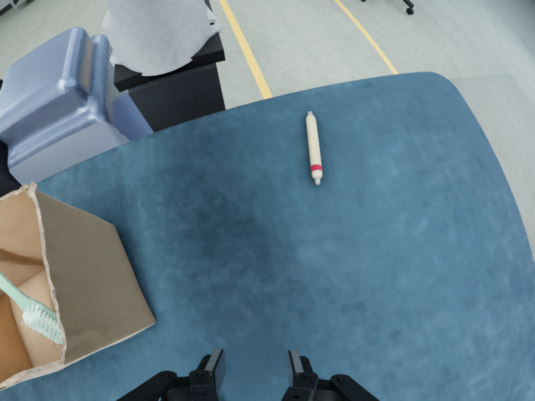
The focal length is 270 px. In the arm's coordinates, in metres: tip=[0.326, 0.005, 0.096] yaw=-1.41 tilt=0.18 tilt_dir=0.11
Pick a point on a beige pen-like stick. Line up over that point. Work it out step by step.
Beige pen-like stick: pixel (314, 169)
Spot straight below the gripper: (258, 337)
Offset right in the image ≈ 0.062 m
Offset up in the image ≈ 0.184 m
Image right, in the arm's axes = (cos(yaw), sin(yaw)) = (cos(-1.41), sin(-1.41)) = (0.160, -0.987)
Image up, in the arm's axes = (-sin(yaw), cos(yaw)) = (0.987, 0.160)
Move = offset right * image right + offset up * image up = 0.062 * (0.160, -0.987) + 0.184 * (0.987, 0.160) = (0.192, -0.032) m
Goal = tip + move = (0.326, 0.005) + (0.192, -0.032) = (0.518, -0.027) m
Distance to move = sqrt(0.192^2 + (-0.032)^2) = 0.195 m
Lined up before moving (within 0.02 m)? 0.195 >= 0.02, so no
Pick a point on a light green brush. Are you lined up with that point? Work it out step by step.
Light green brush: pixel (48, 322)
Spot straight below the gripper: (258, 337)
Offset right in the image ≈ -0.227 m
Offset up in the image ≈ -0.002 m
Image right, in the arm's axes = (cos(yaw), sin(yaw)) = (cos(-1.41), sin(-1.41)) = (0.160, -0.987)
Image up, in the arm's axes = (-sin(yaw), cos(yaw)) = (0.987, 0.160)
Move = offset right * image right + offset up * image up = -0.227 * (0.160, -0.987) + (-0.002) * (0.987, 0.160) = (-0.038, 0.224) m
Goal = tip + move = (0.326, 0.005) + (-0.038, 0.224) = (0.288, 0.229) m
Distance to move = sqrt((-0.038)^2 + 0.224^2) = 0.227 m
Lined up (within 0.02 m)? 0.227 >= 0.02, so no
